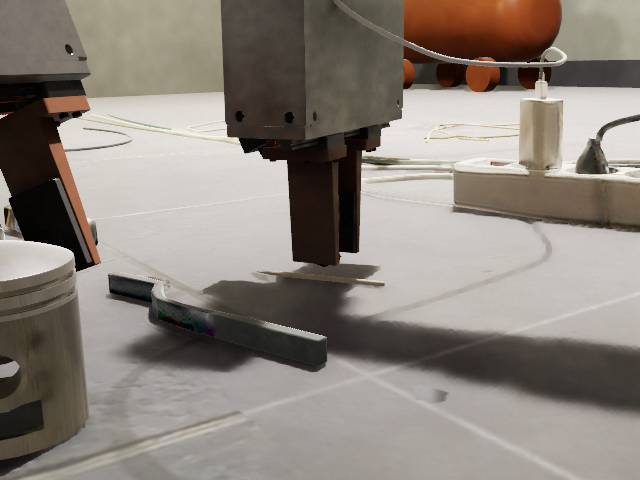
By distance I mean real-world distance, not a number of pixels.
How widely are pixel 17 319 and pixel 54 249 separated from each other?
0.034 metres

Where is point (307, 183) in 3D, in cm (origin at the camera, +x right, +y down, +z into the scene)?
(-0.7, -3.1, 42.7)

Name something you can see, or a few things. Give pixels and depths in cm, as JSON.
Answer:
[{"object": "thin rod", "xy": [297, 275], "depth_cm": 46.3}, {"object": "white charger", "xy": [544, 127], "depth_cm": 61.2}, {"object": "white power strip", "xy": [520, 194], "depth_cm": 62.3}]

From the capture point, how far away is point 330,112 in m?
0.390

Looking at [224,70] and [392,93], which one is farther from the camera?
[392,93]

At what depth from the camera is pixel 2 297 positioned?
0.816 ft

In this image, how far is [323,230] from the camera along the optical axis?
16.98 inches

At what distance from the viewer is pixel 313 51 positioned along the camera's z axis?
0.366m

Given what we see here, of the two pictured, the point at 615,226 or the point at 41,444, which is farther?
the point at 615,226

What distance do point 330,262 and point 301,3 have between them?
14.5 centimetres

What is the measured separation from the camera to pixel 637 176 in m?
0.604

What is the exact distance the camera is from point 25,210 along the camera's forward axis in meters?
0.309

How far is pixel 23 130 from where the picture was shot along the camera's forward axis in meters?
0.305

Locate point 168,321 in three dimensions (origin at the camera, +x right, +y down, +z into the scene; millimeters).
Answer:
(-75, 40, 387)

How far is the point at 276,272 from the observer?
46.9 cm

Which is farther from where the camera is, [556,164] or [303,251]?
[556,164]

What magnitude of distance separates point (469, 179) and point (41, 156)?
416 mm

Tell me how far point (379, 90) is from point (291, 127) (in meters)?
0.101
